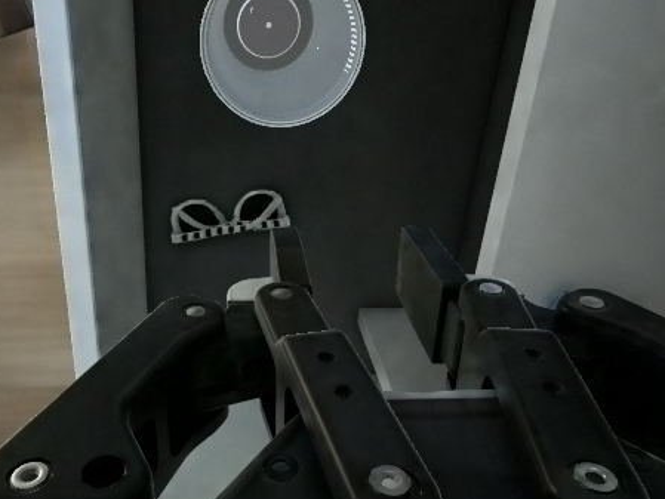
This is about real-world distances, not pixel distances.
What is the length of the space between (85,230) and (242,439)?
0.342 meters

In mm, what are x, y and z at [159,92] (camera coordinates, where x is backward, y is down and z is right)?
(-552, -147, -163)

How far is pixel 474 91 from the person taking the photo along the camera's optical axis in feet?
1.986

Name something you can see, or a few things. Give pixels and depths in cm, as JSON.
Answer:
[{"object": "clear cup", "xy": [311, 40], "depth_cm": 55.2}, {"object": "sunglasses", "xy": [199, 215], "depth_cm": 60.7}]

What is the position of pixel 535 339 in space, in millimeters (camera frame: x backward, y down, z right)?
(-107, 15, 33)

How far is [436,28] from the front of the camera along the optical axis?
1.881ft

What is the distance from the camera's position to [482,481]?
0.085m

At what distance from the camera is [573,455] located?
82mm

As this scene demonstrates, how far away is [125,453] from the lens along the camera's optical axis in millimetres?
81

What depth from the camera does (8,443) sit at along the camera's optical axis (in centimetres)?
8.1

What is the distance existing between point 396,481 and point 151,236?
575 mm

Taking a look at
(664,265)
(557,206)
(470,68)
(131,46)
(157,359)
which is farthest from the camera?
(470,68)

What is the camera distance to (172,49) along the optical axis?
0.539 m

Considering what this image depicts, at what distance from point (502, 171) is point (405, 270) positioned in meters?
0.210

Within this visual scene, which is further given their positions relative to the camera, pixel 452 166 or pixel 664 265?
pixel 452 166

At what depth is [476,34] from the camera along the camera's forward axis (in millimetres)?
582

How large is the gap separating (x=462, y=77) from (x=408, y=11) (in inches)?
3.30

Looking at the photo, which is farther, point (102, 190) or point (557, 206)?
point (102, 190)
